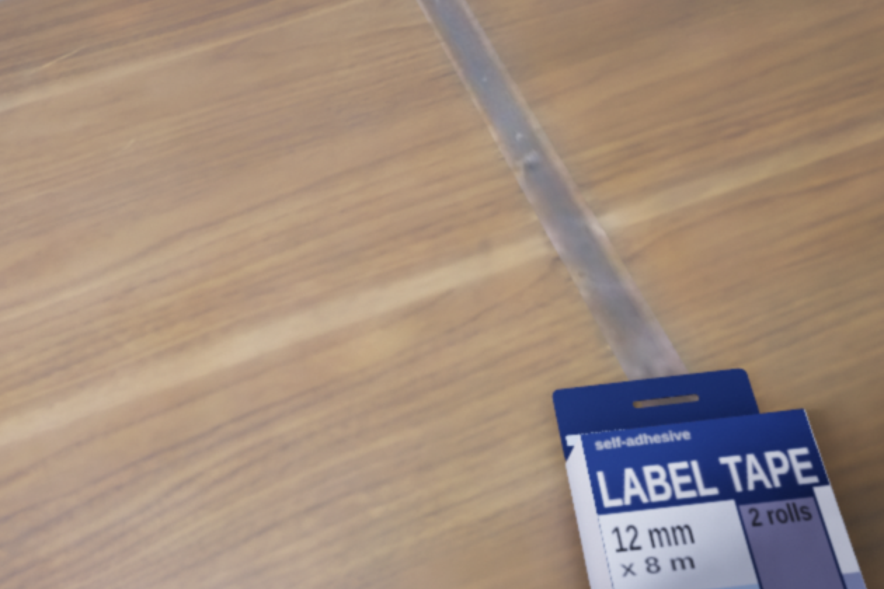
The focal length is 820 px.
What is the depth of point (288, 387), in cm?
33.4
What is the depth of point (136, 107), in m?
0.405
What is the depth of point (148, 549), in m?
0.308
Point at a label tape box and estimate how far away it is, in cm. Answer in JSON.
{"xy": [664, 488], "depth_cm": 27.1}
